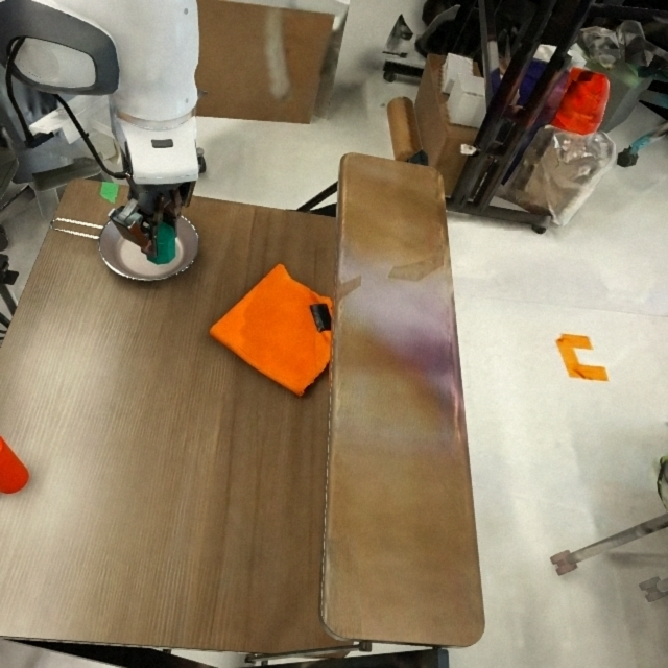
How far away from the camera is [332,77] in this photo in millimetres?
2105

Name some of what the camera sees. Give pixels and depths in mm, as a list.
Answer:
- orange folded cloth (300, 319): 843 mm

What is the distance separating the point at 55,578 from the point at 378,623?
13.22 inches

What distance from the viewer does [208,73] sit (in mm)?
2004

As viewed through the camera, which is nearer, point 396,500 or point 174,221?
point 396,500

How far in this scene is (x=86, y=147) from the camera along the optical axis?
4.315 feet

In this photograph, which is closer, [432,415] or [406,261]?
[432,415]

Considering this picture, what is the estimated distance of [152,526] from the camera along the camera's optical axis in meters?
0.678

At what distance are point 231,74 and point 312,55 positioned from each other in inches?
10.68

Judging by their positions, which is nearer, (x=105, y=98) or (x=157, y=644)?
(x=157, y=644)

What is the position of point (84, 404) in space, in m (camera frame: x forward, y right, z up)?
(0.742, -0.299, -0.084)

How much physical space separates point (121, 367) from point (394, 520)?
39.6 cm

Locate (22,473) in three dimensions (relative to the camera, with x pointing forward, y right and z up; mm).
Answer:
(663, -333, -149)

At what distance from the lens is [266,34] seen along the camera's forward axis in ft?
6.302

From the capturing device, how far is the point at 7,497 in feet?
2.194

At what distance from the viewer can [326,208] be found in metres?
0.999

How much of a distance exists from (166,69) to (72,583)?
0.514m

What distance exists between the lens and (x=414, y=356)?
70.7 cm
